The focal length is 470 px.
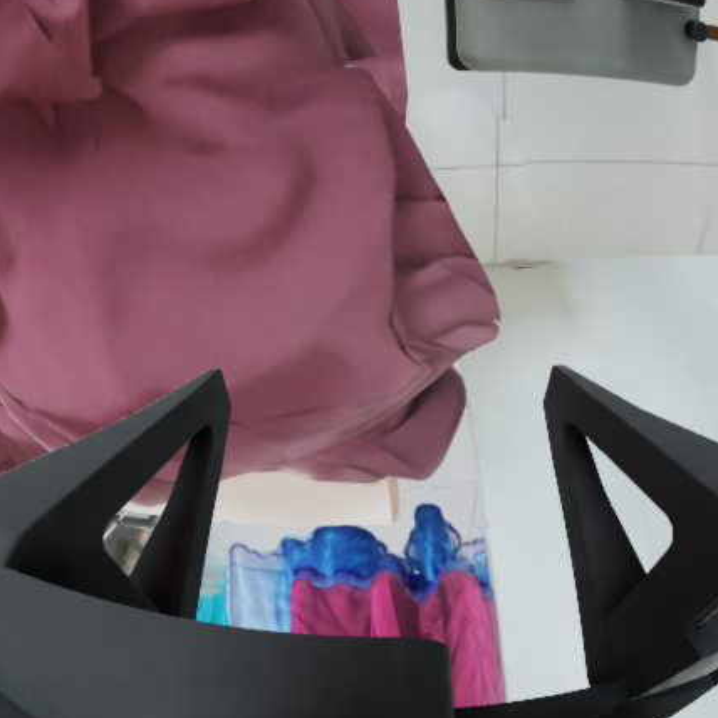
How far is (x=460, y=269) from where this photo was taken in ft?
0.720

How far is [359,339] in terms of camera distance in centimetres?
21.1

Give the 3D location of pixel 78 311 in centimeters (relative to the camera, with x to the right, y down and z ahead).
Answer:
(-14.4, -2.0, 20.9)

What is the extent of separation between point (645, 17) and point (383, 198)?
2.505ft

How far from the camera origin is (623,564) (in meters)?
0.087

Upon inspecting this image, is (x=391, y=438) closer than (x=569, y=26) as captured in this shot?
Yes

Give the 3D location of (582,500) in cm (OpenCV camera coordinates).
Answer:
(5.1, 3.4, 9.6)

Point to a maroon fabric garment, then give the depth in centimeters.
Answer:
(171, 205), 16.7 centimeters

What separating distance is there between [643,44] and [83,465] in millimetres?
902

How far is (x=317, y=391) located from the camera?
23.4cm

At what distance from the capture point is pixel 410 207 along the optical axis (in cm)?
19.6

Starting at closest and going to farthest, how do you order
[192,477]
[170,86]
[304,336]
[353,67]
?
[192,477] → [170,86] → [353,67] → [304,336]

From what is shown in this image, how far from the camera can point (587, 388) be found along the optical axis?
93mm

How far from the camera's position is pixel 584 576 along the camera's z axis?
9.0 centimetres

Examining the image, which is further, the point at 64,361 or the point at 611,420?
the point at 64,361

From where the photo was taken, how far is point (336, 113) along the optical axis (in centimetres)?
16.0

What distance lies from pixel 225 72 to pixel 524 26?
0.675 metres
